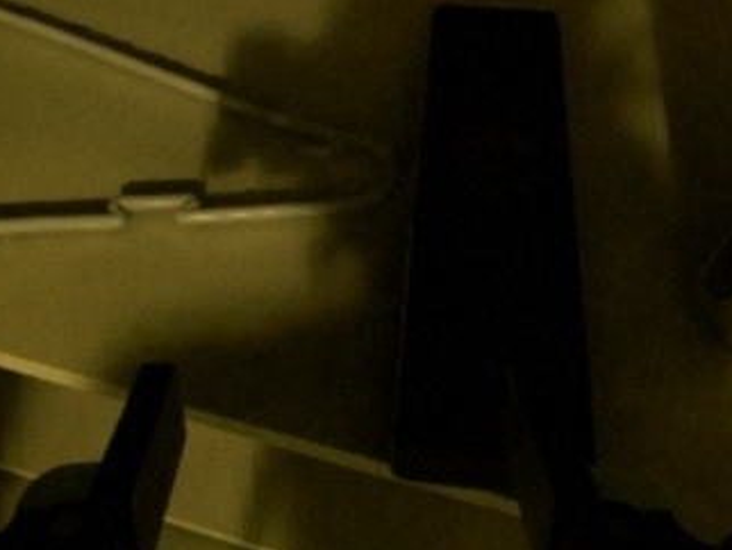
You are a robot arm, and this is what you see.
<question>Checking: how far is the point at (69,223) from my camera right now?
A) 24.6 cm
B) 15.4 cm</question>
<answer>A</answer>
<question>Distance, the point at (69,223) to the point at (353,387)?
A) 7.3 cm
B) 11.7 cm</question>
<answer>B</answer>
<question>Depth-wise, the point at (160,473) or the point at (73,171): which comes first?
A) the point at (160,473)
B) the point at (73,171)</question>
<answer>A</answer>
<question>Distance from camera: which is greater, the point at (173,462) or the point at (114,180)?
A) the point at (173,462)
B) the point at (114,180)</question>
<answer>B</answer>
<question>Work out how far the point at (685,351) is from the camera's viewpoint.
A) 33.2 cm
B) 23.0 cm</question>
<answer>B</answer>
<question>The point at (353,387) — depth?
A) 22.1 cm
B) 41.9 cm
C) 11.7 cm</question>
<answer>A</answer>
